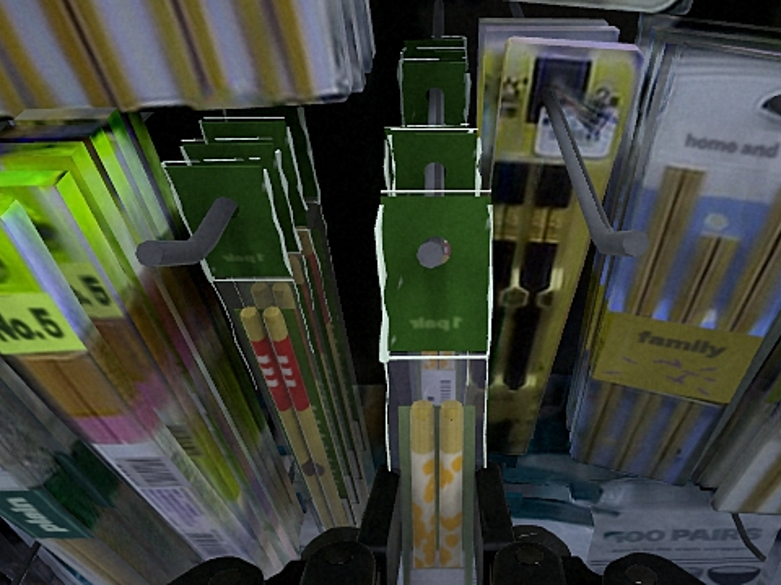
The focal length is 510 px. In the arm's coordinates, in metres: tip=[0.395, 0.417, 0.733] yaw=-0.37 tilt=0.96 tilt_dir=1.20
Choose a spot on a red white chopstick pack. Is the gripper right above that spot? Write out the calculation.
Red white chopstick pack: pixel (326, 485)
Spot straight below the gripper: below the picture
Gap right in the picture ~ -0.052 m
Gap up in the picture ~ 0.046 m
Picture right, in the arm's axes = (cos(yaw), sin(yaw)) = (cos(-0.37), sin(-0.37)) = (0.932, -0.362)
Picture up, in the arm's axes = (-sin(yaw), cos(yaw)) = (0.362, 0.932)
Move = gap right * picture right + gap up * picture up = -0.052 * (0.932, -0.362) + 0.046 * (0.362, 0.932) = (-0.032, 0.062) m
New position = tip + move = (0.395, 0.417) + (-0.032, 0.062) = (0.363, 0.479) m
Distance to move = sqrt((-0.032)**2 + 0.062**2) = 0.070 m
Lined up (within 0.02 m)? 0.070 >= 0.02, so no
